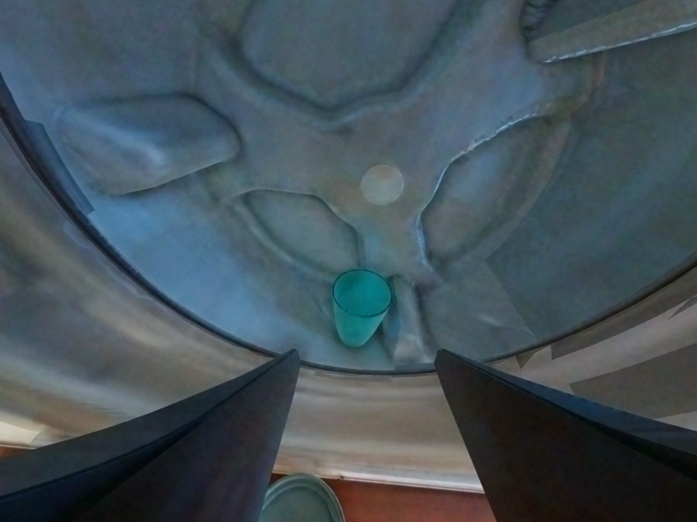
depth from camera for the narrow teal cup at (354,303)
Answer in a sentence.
It's 171 millimeters away.
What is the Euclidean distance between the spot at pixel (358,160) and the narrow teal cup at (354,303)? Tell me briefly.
Just about 105 millimeters.
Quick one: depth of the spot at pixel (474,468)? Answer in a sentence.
The camera is 152 millimeters from the spot at pixel (474,468).
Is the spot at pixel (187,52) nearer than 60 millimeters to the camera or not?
No
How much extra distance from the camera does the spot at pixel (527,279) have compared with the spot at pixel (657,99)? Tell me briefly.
Estimated 57 millimeters.
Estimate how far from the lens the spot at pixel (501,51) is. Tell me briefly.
92 millimeters or so.
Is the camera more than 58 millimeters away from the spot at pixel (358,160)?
Yes
